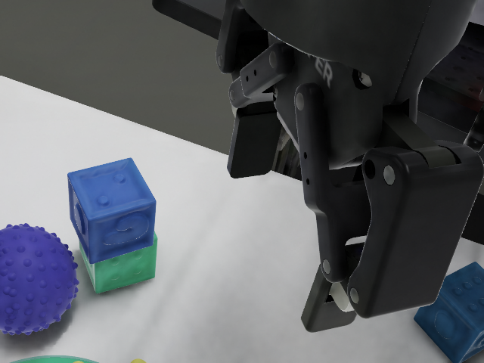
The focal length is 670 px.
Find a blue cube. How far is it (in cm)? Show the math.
Pixel: (115, 212)
Edges: (99, 165), (126, 253)
Size in the image = √((126 - 99)² + (253 - 165)²) = 92 px
True size ≈ 7.4 cm
Depth = focal length · true size / size in the image = 670 · 7.4 / 92 = 53.9 cm
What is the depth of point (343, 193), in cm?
22.6
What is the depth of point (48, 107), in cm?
74.0
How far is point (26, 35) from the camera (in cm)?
209.3
